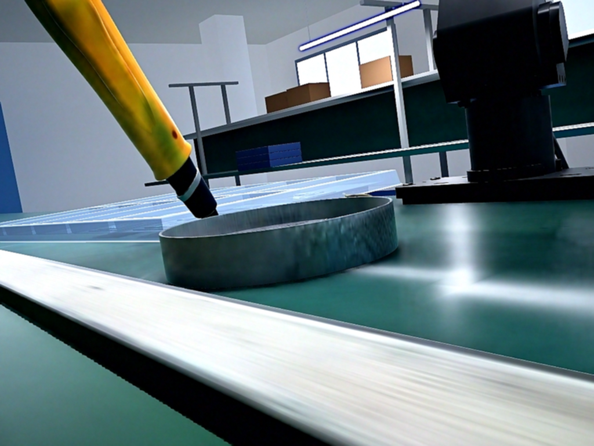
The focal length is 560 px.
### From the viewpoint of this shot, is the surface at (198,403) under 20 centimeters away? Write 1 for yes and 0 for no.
1

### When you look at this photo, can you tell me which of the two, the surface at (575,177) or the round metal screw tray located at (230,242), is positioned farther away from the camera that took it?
The surface at (575,177)

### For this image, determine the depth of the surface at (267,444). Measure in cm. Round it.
Approx. 12 centimeters

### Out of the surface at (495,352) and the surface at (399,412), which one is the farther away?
The surface at (495,352)

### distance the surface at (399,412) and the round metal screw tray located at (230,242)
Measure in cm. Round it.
Approx. 16 centimeters

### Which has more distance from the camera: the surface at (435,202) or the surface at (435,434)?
The surface at (435,202)

